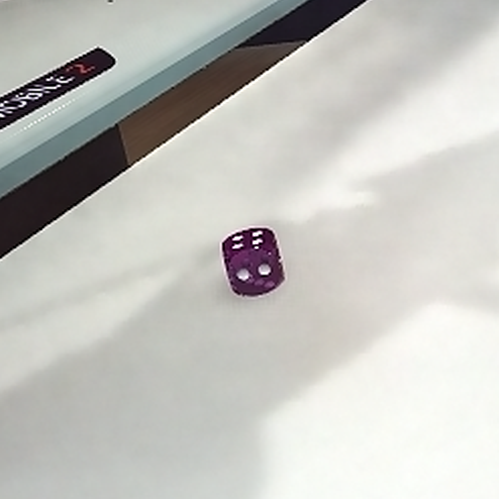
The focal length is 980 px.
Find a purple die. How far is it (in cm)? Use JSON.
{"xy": [253, 257], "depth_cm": 22.0}
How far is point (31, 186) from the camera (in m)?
0.63
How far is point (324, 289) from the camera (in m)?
0.22
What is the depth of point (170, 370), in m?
0.20
